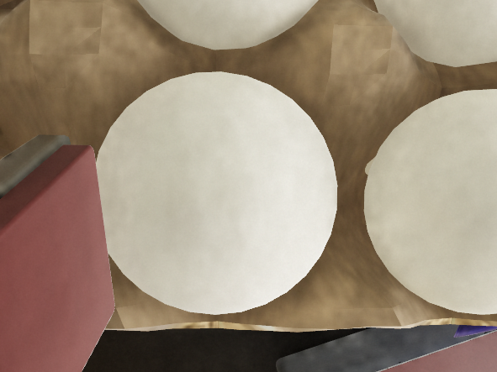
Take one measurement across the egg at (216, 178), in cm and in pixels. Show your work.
Real size ≈ 3.8 cm
Endpoints: (202, 72), (235, 312)
Apparent size = √((235 − 202)² + (312 − 72)²) = 242 px
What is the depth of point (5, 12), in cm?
14.7
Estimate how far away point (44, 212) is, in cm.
6.1
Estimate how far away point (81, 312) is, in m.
0.071
